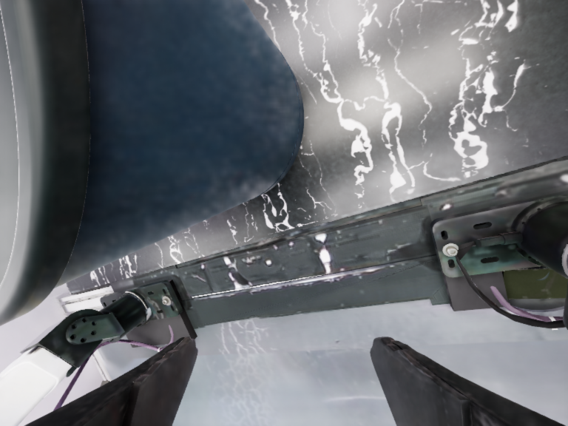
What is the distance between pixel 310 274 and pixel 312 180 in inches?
5.61

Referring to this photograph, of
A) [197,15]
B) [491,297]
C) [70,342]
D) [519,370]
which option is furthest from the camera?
[70,342]

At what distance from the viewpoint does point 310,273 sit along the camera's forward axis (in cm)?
33.6

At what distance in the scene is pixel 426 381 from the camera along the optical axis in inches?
2.88

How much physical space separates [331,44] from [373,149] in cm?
13.0

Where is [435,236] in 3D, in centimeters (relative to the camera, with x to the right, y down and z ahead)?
(17.1, 2.6, 25.1)

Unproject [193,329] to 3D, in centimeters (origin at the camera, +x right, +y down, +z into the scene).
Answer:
(-17.7, 22.8, 43.7)

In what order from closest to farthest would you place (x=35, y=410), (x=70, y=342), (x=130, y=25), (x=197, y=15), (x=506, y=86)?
1. (x=130, y=25)
2. (x=197, y=15)
3. (x=506, y=86)
4. (x=70, y=342)
5. (x=35, y=410)

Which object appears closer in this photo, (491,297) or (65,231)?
(65,231)

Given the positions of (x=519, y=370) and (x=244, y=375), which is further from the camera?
(x=244, y=375)

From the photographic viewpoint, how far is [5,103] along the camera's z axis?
0.225ft

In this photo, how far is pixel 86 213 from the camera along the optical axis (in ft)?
0.234

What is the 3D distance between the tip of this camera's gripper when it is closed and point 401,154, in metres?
0.242

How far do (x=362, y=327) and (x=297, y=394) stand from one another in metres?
0.194

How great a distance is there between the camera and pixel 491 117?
22.9 cm

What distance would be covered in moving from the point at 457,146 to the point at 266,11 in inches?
10.65

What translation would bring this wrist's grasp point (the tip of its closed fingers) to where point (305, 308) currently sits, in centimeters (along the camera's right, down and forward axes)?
(3.3, 9.5, 24.6)

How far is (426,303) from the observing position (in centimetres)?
29.3

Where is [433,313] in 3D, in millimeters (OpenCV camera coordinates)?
(197, 133, 294)

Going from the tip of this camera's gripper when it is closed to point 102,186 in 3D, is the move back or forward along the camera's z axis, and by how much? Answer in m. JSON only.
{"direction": "back", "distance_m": 0.034}

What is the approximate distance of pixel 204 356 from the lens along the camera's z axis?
1.474 feet

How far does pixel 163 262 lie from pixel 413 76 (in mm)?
473

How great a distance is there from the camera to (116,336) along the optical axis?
1.154ft

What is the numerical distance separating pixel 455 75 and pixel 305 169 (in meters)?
0.183

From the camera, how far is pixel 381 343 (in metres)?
0.101

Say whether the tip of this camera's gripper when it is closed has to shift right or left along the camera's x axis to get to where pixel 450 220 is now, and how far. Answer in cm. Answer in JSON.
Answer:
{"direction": "right", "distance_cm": 18.1}

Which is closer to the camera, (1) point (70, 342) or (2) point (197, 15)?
(2) point (197, 15)
